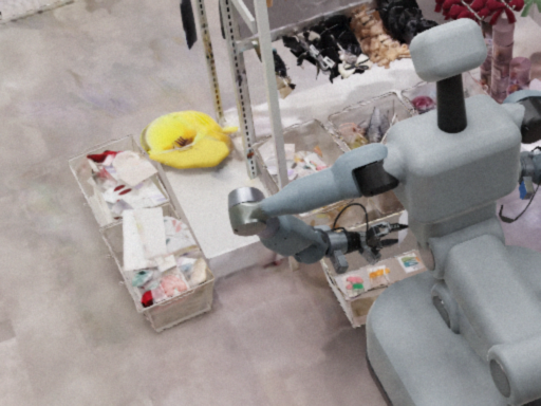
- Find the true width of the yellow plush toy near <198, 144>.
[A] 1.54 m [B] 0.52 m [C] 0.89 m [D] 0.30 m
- [D]
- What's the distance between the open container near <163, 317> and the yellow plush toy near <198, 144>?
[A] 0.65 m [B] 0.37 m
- [A]
